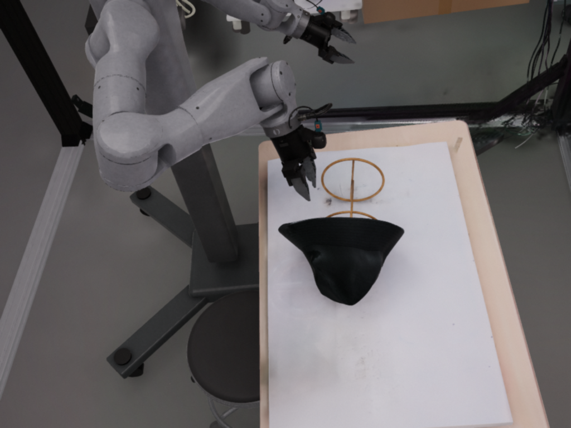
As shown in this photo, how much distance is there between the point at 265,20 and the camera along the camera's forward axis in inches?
66.61

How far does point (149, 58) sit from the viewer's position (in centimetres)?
143.1

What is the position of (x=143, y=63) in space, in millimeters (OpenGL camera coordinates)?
(-265, 281, -1216)

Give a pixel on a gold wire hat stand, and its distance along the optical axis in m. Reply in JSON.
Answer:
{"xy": [380, 189], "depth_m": 1.688}

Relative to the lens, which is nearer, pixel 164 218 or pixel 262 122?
pixel 262 122

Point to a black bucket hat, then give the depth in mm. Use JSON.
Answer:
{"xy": [334, 263], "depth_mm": 1442}

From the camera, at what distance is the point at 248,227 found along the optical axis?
7.576 feet

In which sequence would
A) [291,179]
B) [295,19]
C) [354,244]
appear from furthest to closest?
[295,19] > [354,244] > [291,179]

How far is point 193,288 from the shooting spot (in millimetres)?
2186

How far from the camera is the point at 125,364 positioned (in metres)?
2.075

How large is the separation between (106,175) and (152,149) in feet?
0.326

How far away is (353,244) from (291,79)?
1.288 ft

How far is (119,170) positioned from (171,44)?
18.50 inches

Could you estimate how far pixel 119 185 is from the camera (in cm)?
111.2

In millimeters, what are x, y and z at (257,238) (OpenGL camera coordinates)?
(-98, -85, -2277)

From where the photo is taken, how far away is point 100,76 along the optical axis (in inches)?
45.84

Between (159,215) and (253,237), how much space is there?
393 millimetres

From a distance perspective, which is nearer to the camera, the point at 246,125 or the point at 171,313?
the point at 246,125

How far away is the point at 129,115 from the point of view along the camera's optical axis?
3.584ft
